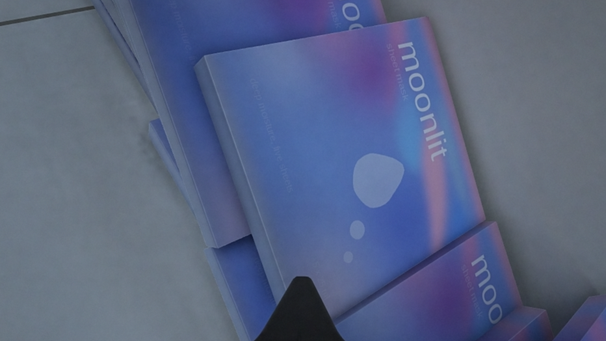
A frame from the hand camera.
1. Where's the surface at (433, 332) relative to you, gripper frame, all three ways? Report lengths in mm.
right by 71, then down by 107, then forward by 83
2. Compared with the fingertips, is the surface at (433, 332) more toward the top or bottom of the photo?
bottom
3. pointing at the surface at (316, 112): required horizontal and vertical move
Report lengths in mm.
right by 6, then up by 13
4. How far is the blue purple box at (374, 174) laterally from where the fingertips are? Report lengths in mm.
right by 38
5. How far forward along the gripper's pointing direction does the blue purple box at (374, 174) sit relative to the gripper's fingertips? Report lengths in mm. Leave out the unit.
121
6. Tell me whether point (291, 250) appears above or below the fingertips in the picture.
above
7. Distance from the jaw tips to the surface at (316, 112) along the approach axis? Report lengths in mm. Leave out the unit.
121
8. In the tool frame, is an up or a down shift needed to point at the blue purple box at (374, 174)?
down
